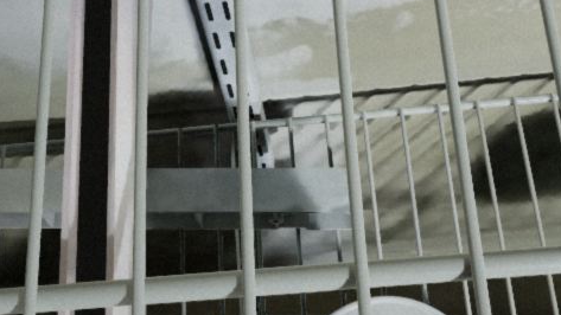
I'd like the distance from the camera to the point at (x=216, y=249). Answer in cm. Roughly 97.0 cm
I'd like the distance from the camera to the point at (x=152, y=122). Answer in cm. Roughly 71.4 cm
I'd like the distance from the camera to the point at (x=297, y=288). Answer in cm. Roughly 21.6 cm
